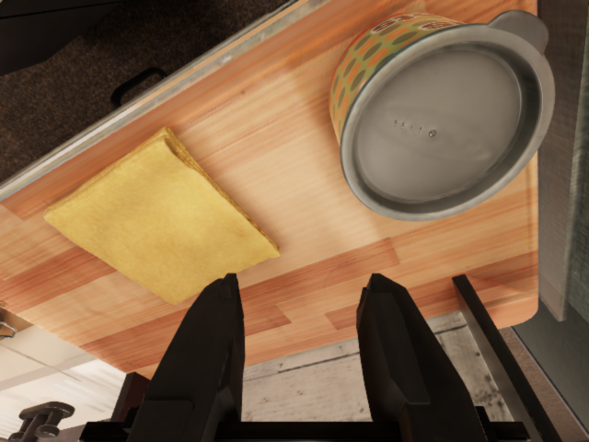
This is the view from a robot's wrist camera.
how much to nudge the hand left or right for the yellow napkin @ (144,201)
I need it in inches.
3.4 inches to the left.
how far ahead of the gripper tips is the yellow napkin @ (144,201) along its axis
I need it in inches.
2.9 inches.
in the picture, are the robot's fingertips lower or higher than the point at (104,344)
Higher.
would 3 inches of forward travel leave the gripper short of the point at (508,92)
No.
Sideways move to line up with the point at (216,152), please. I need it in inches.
1.7 inches to the left.
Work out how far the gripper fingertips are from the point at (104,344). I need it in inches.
10.8 inches.
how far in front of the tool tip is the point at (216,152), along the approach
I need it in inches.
3.4 inches.
